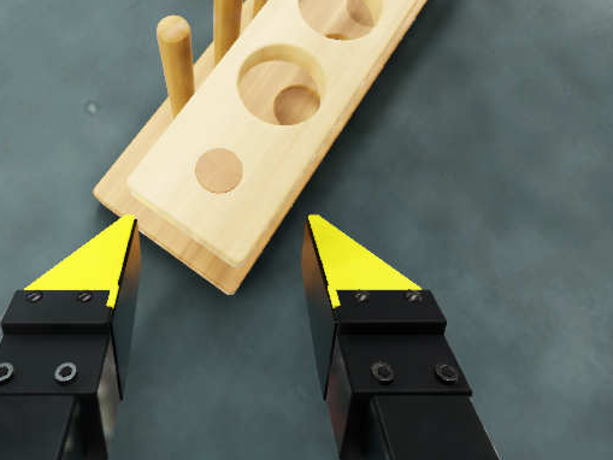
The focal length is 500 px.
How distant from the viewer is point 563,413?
21.3 cm

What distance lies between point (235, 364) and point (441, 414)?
10.4 centimetres

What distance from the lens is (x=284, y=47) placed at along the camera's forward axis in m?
0.13

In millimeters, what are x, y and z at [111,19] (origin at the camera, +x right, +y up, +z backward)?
(-91, 97, -207)

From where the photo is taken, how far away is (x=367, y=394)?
0.341 feet

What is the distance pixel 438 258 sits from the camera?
0.21 metres

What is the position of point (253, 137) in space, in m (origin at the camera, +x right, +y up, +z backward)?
(-0.014, 0.023, -0.121)

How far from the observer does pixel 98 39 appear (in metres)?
0.20

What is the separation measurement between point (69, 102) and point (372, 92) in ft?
0.44

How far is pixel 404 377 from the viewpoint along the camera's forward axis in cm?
10.7

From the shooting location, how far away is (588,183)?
23.3 cm

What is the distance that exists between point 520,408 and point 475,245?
5.9 centimetres

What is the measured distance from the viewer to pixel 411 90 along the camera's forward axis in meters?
0.23

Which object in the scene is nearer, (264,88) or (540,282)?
(264,88)

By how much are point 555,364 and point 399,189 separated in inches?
3.26
